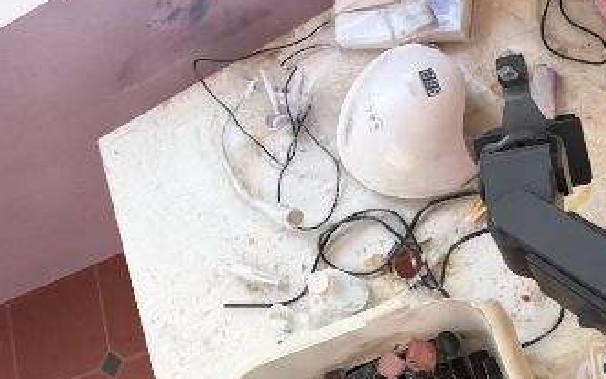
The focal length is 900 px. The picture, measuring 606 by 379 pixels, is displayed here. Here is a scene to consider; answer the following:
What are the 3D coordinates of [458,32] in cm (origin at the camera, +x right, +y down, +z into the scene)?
(19.3, -19.7, 115.4)

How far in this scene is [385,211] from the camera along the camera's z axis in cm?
114.4

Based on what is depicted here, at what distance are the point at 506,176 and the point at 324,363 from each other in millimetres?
364

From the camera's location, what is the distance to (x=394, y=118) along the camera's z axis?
107.5cm

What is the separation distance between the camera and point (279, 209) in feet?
3.839

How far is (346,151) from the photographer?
113.4cm

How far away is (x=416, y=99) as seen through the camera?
1068mm

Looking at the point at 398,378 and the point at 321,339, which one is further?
the point at 398,378

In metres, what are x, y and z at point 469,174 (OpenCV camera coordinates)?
(0.198, -0.017, 1.106)

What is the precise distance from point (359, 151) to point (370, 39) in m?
0.172

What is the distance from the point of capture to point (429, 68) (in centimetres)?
108.2

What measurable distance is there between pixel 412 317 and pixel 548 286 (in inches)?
9.69

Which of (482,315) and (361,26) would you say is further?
(361,26)

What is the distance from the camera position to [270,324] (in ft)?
3.790

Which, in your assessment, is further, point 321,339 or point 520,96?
point 321,339

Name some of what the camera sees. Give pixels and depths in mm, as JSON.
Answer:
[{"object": "white plastic bottle", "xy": [346, 290], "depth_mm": 1064}, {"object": "small white box", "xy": [412, 13], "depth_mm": 1159}, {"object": "white uv nail lamp", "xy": [396, 92], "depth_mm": 1078}]

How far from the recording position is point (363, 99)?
1.105m

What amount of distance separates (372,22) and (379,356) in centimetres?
43.1
